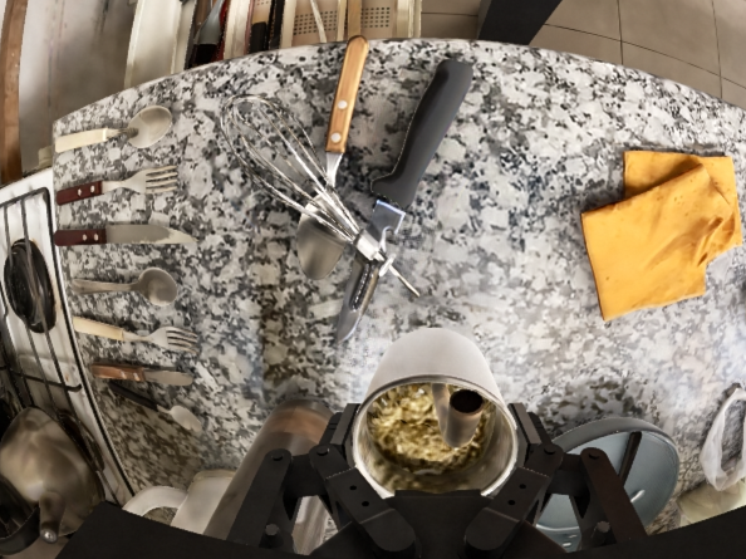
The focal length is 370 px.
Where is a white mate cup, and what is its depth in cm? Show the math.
Pixel: (445, 361)
Endpoints: (356, 413), (508, 410)
Span in the image = √((508 − 356)² + (413 − 410)²) = 152 px
Actual span ≈ 6.4 cm
Distance from the camera = focal length × actual span ÷ span in the image = 370 × 6.4 ÷ 152 = 15.6 cm
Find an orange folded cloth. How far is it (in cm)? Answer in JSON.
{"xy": [682, 220], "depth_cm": 23.5}
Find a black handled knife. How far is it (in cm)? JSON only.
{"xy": [437, 113], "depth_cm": 21.4}
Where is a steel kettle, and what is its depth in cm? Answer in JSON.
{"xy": [55, 467], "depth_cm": 28.0}
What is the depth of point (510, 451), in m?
0.164
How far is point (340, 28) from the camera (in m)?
0.317
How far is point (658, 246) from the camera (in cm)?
24.6
